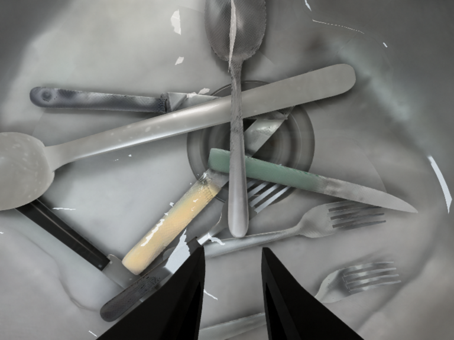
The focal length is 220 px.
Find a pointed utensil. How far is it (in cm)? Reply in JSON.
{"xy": [372, 194], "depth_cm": 15.5}
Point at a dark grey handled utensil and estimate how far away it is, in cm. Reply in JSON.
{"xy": [116, 314], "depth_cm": 17.1}
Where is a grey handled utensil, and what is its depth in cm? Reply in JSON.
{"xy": [49, 96], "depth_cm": 16.1}
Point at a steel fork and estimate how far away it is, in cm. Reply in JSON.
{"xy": [242, 326], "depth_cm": 18.0}
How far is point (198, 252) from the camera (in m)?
0.10
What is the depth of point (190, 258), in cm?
9.0
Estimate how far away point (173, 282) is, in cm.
7.2
